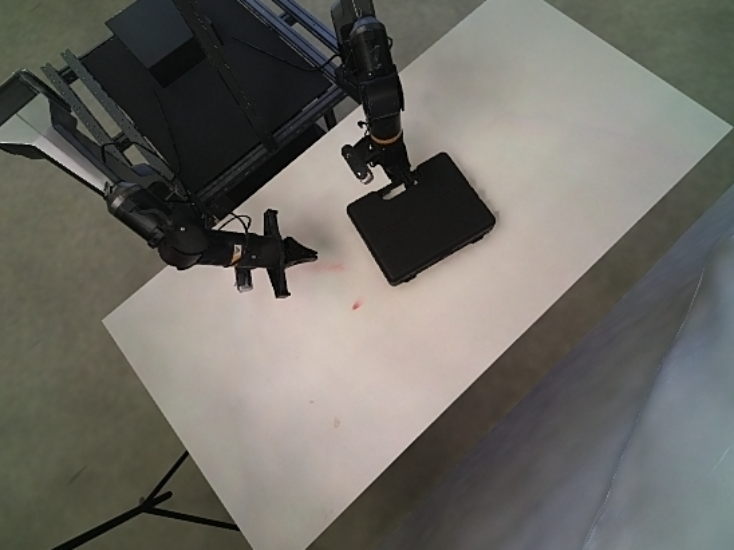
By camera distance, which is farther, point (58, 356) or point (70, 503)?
point (58, 356)

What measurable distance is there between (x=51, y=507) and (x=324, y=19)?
8.996ft

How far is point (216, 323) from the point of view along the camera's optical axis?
81.4 cm

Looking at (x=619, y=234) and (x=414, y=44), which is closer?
(x=619, y=234)

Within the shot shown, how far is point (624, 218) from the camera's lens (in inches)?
29.61

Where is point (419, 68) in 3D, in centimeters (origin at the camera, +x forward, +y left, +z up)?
(93.1, -14.3, 55.3)

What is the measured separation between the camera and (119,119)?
3.349 feet

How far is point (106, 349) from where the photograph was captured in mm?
1652

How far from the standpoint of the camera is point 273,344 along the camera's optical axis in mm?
782

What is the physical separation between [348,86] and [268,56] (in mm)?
317

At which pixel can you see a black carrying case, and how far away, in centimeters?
[422, 242], 73.8 centimeters

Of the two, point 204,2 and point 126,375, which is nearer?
point 204,2

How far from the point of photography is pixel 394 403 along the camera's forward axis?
715 mm

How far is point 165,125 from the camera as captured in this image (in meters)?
1.02

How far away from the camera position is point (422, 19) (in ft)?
6.34

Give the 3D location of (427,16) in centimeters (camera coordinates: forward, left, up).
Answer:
(193.4, -34.2, 144.0)

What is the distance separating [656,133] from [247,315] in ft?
3.45

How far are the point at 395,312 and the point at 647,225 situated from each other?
54.92 inches
